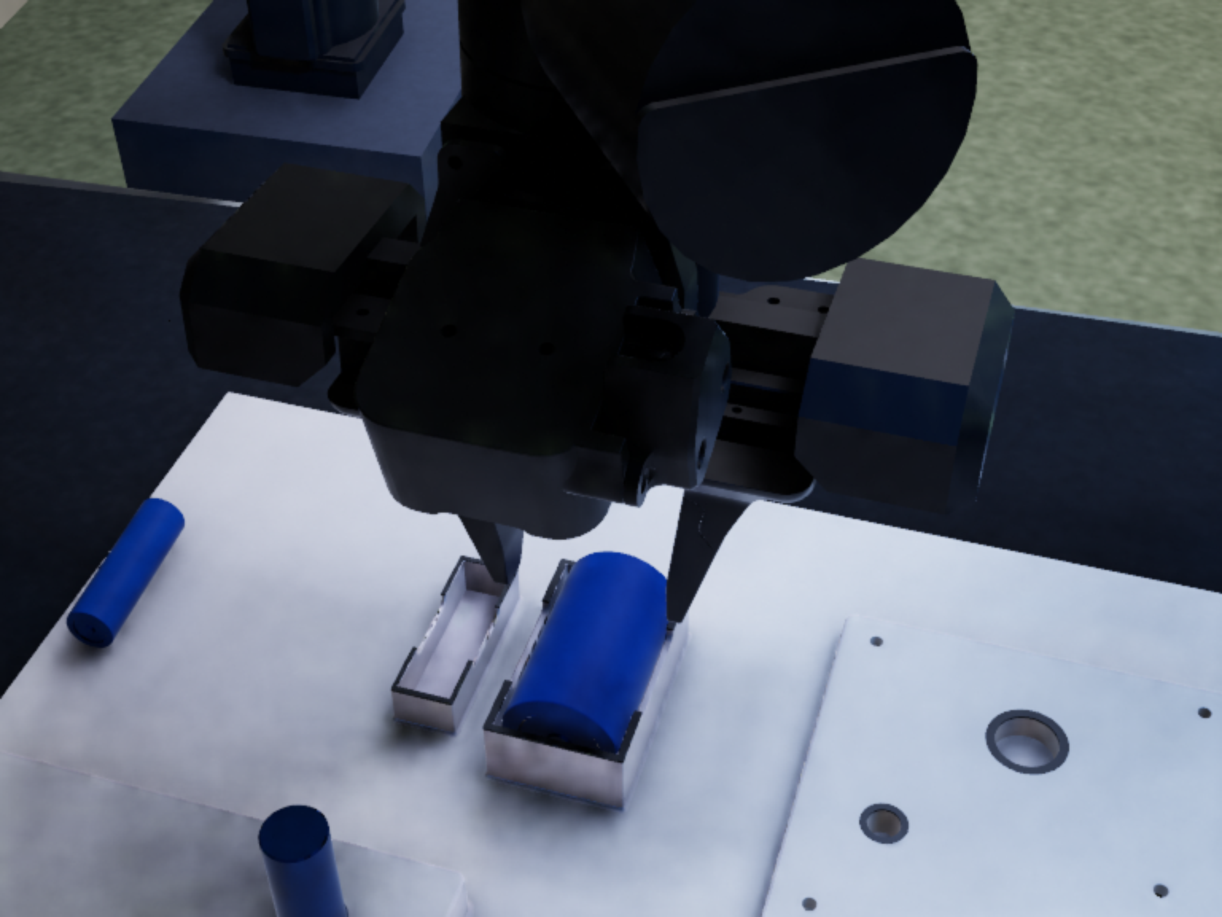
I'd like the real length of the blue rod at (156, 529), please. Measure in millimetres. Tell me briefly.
Roughly 51 mm at its longest.

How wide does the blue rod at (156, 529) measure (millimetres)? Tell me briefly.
15 mm or so.

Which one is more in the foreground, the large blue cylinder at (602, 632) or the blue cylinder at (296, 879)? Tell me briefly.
The blue cylinder is closest.

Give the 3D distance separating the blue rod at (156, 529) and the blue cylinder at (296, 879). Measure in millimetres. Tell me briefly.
They're about 162 mm apart.

